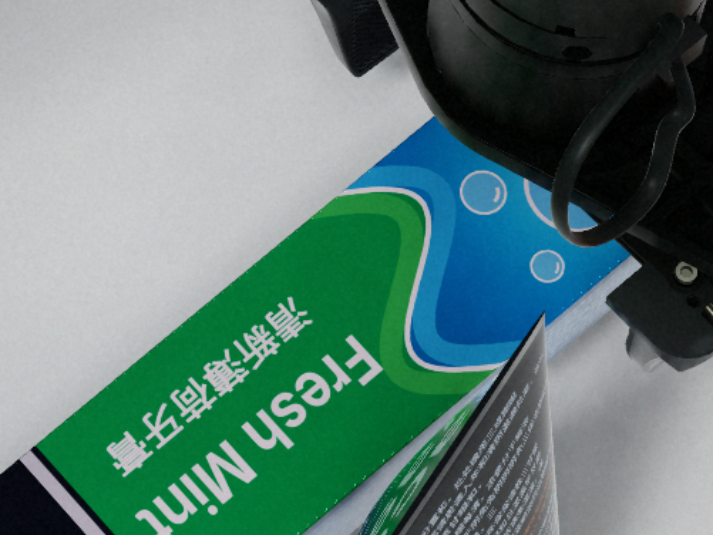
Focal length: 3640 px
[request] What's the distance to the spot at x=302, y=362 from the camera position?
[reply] It's about 83.5cm away.
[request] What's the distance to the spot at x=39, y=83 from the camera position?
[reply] It's about 90.6cm away.
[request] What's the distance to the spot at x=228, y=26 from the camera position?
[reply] It's about 91.0cm away.
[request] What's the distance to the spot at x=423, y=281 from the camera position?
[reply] It's about 84.1cm away.
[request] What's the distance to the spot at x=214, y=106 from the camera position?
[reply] It's about 90.3cm away.
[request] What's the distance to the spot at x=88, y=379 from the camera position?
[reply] It's about 88.0cm away.
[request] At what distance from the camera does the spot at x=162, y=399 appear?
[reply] Its depth is about 83.3cm.
